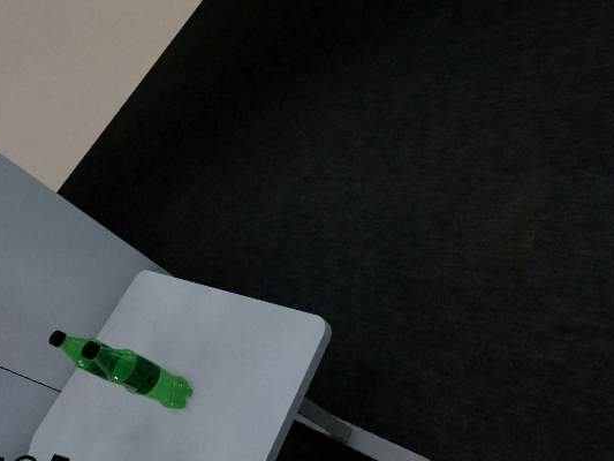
<question>Would you say the green bottle near (154,379) sits under 0.7 meters away from the camera? Answer yes or no.</question>
<answer>No</answer>
<question>I want the one farther from the camera, the spot at (514,294) or the spot at (227,430). Answer in a sentence.</question>
<answer>That's the spot at (514,294).</answer>
<question>distance camera the spot at (545,181)
Tell me briefly.</question>
<answer>1.71 meters from the camera.</answer>
<question>does the spot at (394,249) sit closer to the lens than the spot at (36,443) does
Answer yes or no.</question>
<answer>No</answer>
